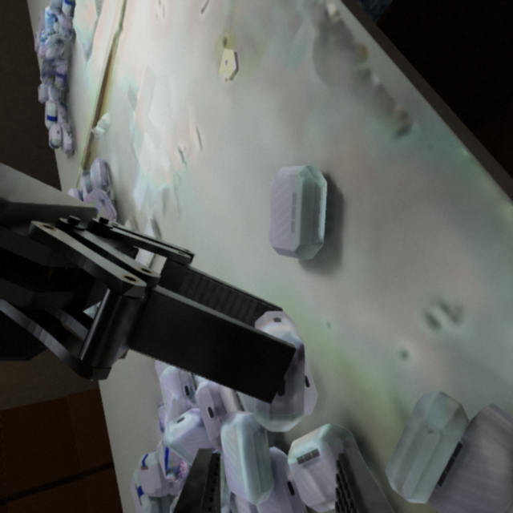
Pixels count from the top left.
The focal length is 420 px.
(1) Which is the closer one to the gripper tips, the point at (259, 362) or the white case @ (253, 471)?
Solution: the point at (259, 362)
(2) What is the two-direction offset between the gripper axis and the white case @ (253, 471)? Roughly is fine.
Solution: left by 0.01 m, down by 0.08 m
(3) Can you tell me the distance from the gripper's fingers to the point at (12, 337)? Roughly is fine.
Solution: 0.12 m
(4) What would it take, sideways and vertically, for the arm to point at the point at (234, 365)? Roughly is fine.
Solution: left by 0.02 m, up by 0.04 m
